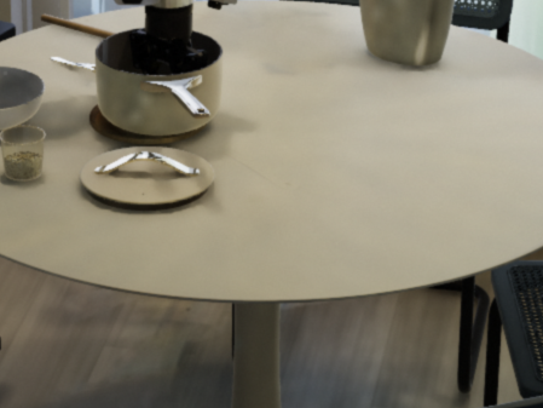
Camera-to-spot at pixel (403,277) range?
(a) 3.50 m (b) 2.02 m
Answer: a
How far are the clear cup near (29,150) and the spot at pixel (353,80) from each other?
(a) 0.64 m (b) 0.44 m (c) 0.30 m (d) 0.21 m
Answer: a
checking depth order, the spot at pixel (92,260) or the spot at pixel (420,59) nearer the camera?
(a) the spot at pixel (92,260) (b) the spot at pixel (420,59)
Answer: a
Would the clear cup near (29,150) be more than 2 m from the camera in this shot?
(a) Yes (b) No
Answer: a
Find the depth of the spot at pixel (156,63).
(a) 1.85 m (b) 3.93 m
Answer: b
